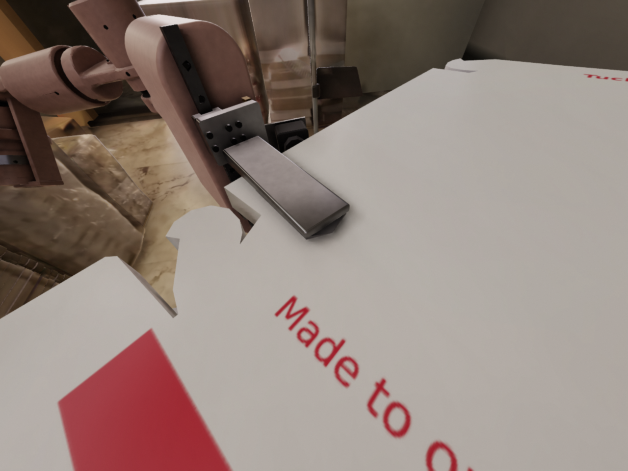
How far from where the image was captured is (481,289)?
0.258ft

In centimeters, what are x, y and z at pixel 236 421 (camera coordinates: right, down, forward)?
(-2.2, 5.2, 6.1)

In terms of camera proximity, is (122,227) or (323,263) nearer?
(323,263)

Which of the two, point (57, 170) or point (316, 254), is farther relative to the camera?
point (57, 170)

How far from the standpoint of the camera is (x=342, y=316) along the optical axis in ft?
0.251

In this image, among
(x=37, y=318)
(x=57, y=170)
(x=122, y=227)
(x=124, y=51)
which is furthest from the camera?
(x=122, y=227)

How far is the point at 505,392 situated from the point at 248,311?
3.19 inches

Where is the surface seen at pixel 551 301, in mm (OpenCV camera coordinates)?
(81, 23, 74)

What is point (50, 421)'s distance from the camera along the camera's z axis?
6.3 cm

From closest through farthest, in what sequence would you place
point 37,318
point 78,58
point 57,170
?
point 37,318
point 78,58
point 57,170

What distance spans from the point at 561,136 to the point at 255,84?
4.474 feet

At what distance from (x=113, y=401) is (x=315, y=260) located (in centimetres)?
7.7

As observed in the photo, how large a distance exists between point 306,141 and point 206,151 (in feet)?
0.218

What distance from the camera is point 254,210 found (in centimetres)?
11.3

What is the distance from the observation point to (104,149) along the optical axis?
1214 mm

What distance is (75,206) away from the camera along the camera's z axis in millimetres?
969

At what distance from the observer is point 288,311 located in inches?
3.09

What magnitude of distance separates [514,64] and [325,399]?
13.36 inches

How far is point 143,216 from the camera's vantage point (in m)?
1.447

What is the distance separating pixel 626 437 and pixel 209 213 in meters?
0.156

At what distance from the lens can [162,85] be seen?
11.3 centimetres

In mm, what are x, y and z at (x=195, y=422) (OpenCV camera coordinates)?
(-33, 53, 61)
